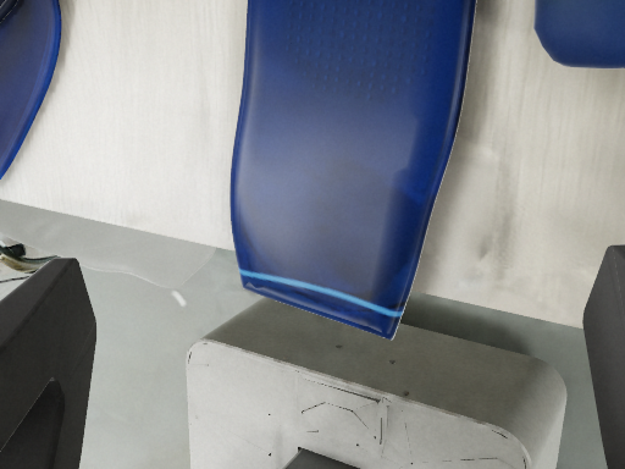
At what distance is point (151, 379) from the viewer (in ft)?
4.931

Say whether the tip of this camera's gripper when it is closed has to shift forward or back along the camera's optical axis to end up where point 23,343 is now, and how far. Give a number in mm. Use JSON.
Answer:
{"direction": "back", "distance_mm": 20}

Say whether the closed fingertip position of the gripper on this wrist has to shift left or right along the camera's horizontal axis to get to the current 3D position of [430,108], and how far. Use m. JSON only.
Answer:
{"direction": "right", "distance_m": 0.037}

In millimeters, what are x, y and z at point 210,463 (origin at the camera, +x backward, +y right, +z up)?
(-1122, -153, -343)

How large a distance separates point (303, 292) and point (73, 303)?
214 mm

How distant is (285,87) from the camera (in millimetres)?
280

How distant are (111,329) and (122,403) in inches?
6.73

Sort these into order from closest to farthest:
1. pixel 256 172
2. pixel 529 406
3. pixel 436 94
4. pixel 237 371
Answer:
pixel 436 94 < pixel 256 172 < pixel 529 406 < pixel 237 371

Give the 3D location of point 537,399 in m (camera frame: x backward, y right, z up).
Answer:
(-0.932, 0.280, -0.206)

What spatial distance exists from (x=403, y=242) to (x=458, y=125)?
0.047m

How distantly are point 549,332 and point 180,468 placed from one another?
0.848m

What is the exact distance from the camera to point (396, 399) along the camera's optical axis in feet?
3.017

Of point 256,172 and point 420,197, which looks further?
point 256,172

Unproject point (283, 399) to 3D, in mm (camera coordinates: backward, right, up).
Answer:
(-1014, -39, -224)

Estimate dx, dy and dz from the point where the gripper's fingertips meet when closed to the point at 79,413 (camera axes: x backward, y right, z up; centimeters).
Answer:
(0.2, -3.2, -1.6)

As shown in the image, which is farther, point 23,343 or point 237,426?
point 237,426

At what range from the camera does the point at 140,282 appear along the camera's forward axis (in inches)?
56.61

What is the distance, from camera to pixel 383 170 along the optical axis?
10.65 inches

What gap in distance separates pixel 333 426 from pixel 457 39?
80.1 cm

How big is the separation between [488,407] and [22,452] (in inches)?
34.20

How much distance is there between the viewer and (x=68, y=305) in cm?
9.0

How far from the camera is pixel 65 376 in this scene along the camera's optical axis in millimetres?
89

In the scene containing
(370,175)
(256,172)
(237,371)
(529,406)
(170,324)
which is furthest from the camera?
(170,324)

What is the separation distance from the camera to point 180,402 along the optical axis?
4.862ft

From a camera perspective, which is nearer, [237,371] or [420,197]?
[420,197]

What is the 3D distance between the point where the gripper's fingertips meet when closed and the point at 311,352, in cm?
93.5

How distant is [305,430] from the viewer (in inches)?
39.66
